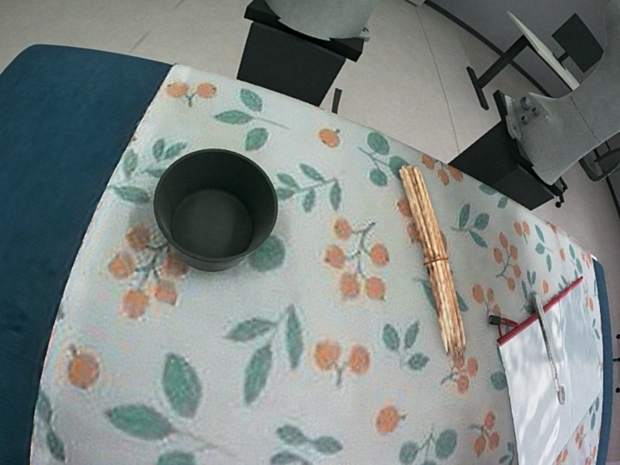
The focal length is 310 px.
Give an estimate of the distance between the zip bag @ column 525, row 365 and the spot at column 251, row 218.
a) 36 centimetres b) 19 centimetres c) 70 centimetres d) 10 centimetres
a
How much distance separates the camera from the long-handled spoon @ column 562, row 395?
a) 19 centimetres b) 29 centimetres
b
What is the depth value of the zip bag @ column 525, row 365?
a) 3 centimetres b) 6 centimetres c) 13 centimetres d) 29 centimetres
d
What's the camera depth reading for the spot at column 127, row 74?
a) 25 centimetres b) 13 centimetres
a
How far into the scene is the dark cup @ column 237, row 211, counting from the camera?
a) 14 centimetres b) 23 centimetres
b
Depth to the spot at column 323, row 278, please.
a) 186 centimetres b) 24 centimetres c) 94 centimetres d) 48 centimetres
b
